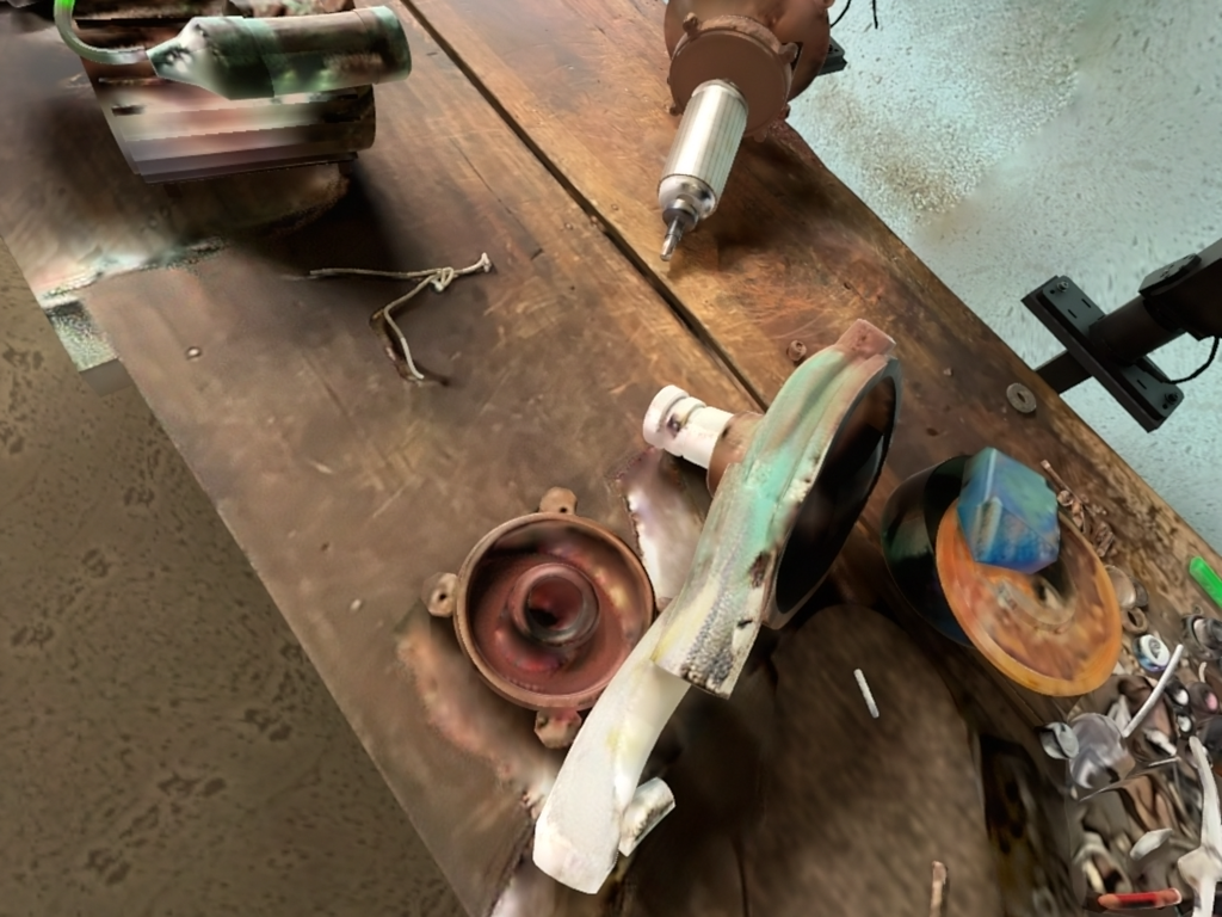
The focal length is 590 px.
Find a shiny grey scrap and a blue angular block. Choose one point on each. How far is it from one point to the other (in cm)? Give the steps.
Shiny grey scrap: at (1112, 761), depth ≈ 47.7 cm
Blue angular block: at (1013, 527), depth ≈ 43.9 cm
Offset in the image plane ≈ 22.0 cm
Depth offset = 47.7 − 43.9 = 3.8 cm
Straight-line distance = √(offset in the image plane² + depth offset²) = √(22.0² + 3.8²) = 22.3 cm
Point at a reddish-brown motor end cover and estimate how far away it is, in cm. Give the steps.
Location: (536, 619)
Edge pixels: (481, 679), (624, 540)
Size in pixels = √((624 − 481)² + (679 − 540)²) = 199 px
Physical size ≈ 13.2 cm
Distance = focal length × physical size / size in pixels = 590 × 13.2 / 199 = 39.1 cm
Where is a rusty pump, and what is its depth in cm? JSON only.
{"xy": [711, 57], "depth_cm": 60.9}
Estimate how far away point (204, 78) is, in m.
0.343
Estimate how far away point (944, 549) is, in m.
0.450
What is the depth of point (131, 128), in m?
0.392
